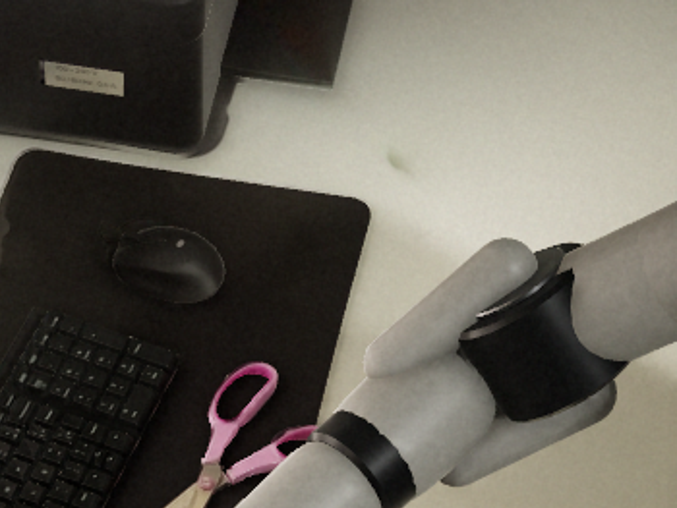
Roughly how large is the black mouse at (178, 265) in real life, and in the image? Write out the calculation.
Physical size ≈ 8.4 cm
Opposite edges: (118, 246), (222, 280)
Apparent size = sqrt((222 - 118)^2 + (280 - 246)^2) = 109 px
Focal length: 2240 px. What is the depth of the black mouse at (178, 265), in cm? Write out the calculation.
Distance = focal length * physical size / apparent size = 2240 * 8.4 / 109 = 172.6 cm
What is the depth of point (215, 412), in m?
1.58
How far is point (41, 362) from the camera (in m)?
1.60
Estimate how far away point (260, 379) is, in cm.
161.6
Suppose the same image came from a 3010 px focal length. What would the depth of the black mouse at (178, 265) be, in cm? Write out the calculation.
Distance = focal length * physical size / apparent size = 3010 * 8.4 / 109 = 232.0 cm
